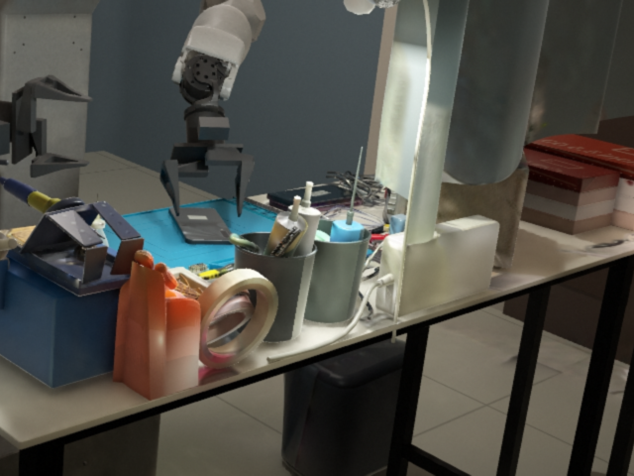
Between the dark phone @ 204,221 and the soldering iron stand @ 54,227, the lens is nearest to the soldering iron stand.
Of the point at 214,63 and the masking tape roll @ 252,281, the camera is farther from the point at 214,63.
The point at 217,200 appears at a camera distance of 1.85 metres.
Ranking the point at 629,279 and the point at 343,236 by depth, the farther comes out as the point at 629,279.
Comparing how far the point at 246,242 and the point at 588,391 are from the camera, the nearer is the point at 246,242.
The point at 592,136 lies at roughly 3.26 metres from the camera.
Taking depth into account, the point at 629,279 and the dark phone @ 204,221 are 0.76 metres apart.
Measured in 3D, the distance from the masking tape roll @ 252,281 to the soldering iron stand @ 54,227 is 0.21 metres.
